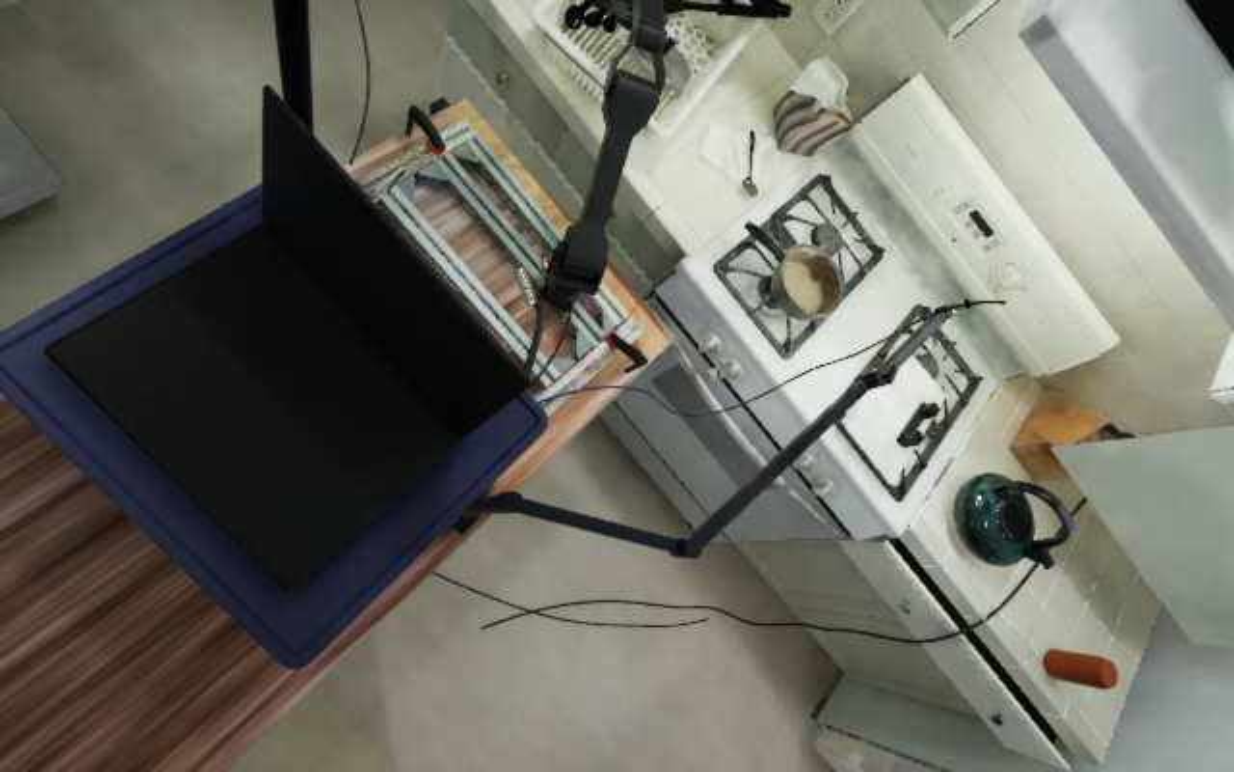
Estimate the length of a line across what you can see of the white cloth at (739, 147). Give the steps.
Real size ≈ 18.0 cm
Opposite edges: (711, 124), (773, 175)
Apparent size = √((773 - 711)² + (175 - 124)²) = 80 px
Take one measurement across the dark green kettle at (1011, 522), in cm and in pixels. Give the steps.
Real size ≈ 20.2 cm
Opposite edges: (999, 567), (1023, 480)
Apparent size = √((1023 - 999)² + (567 - 480)²) = 90 px
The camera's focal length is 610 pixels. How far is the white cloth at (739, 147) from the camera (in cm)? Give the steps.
Depth = focal length · real size / apparent size = 610 · 18.0 / 80 = 137.2 cm
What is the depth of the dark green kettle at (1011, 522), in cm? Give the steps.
Depth = focal length · real size / apparent size = 610 · 20.2 / 90 = 136.9 cm
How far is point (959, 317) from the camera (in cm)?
153.9
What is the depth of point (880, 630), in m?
1.759
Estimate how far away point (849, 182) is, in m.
1.511
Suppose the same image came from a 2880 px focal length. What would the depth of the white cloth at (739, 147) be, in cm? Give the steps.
Depth = focal length · real size / apparent size = 2880 · 18.0 / 80 = 648.0 cm
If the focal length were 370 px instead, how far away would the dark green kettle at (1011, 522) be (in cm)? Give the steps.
Depth = focal length · real size / apparent size = 370 · 20.2 / 90 = 83.0 cm
